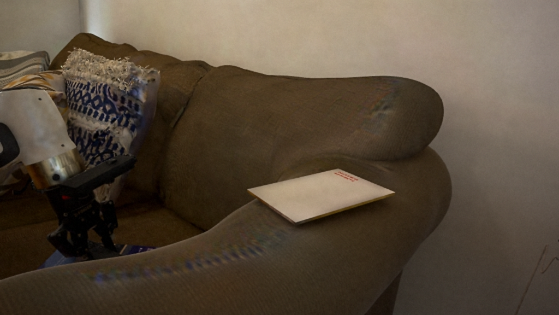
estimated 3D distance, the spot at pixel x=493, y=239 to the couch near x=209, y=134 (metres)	0.747
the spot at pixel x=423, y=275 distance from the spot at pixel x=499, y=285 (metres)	0.191
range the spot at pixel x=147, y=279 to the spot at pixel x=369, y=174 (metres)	0.439
